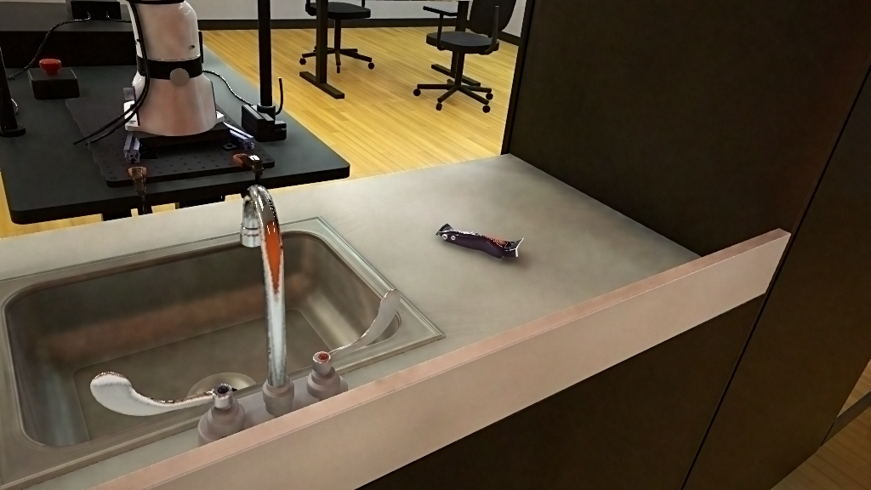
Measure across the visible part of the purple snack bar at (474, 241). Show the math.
Real span ~ 13.4 cm
Edge pixels: (435, 234), (517, 249)
Span in pixels = sqrt((517 - 435)**2 + (249 - 234)**2) = 83 px
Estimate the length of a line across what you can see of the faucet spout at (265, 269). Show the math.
Real span ~ 19.1 cm
Edge pixels: (251, 185), (284, 383)
Span in pixels = sqrt((284 - 251)**2 + (383 - 185)**2) = 201 px
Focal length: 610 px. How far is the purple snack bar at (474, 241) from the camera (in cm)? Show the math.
Distance from the camera = focal length * real span / span in pixels = 610 * 13.4 / 83 = 98.5 cm
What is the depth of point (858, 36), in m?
0.787
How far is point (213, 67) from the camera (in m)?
1.747
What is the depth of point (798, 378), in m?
1.321
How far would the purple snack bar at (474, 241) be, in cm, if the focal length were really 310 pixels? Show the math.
Distance from the camera = focal length * real span / span in pixels = 310 * 13.4 / 83 = 50.0 cm
